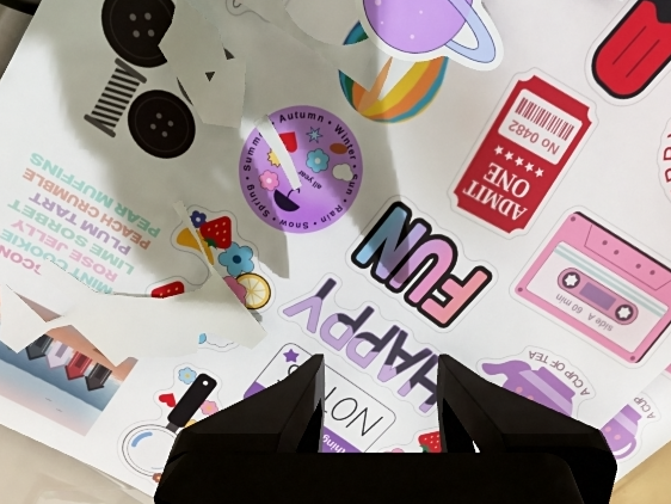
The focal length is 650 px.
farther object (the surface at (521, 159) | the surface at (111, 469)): The surface at (111, 469)
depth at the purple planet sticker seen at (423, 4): 174 mm
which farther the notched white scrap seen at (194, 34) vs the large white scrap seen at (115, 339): The large white scrap
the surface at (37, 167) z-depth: 194 mm
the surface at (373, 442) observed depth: 228 mm
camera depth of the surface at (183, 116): 190 mm
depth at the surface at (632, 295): 201 mm
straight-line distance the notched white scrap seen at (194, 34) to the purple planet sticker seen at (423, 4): 61 mm
